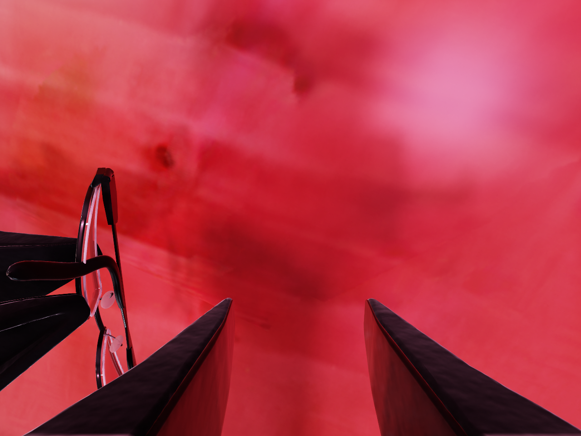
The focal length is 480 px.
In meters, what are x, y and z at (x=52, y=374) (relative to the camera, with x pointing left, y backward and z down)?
(0.187, -0.381, 0.123)

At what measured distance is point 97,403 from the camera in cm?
7.2

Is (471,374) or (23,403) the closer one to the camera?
(471,374)

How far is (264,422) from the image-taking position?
0.356 metres

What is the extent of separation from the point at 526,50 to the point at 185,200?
0.717ft

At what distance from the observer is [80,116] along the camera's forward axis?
0.317 m

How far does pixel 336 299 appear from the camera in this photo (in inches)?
12.53

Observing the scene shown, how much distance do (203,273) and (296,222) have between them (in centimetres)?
7.6

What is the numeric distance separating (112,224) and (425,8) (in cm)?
20.1

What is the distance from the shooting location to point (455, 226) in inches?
11.45

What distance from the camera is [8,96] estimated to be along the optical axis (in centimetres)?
32.3

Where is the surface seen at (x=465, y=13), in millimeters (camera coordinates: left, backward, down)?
(-94, -259, -109)

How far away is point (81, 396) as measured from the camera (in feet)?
1.252

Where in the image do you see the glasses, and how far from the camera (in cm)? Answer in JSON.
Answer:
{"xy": [84, 255], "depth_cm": 15.5}

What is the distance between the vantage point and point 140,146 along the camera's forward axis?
315 millimetres

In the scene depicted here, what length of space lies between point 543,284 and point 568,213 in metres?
0.045

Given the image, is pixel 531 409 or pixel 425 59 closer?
pixel 531 409

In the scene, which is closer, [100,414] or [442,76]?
[100,414]
